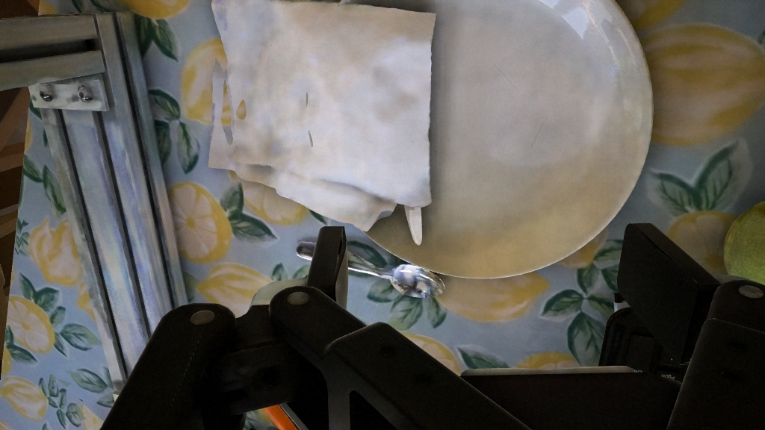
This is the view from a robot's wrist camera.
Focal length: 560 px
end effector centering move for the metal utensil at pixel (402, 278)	11 millimetres to the left; 145 millimetres down
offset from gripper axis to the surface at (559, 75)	81 millimetres to the right; 19 millimetres up
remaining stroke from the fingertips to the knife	209 millimetres
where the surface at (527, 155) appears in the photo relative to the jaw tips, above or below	above
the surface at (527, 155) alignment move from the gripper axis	68 millimetres to the right; 33 millimetres down
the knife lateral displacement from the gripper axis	4 millimetres to the left
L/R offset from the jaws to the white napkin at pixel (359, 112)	42 millimetres to the left
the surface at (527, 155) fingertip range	213 millimetres
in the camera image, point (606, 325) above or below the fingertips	below
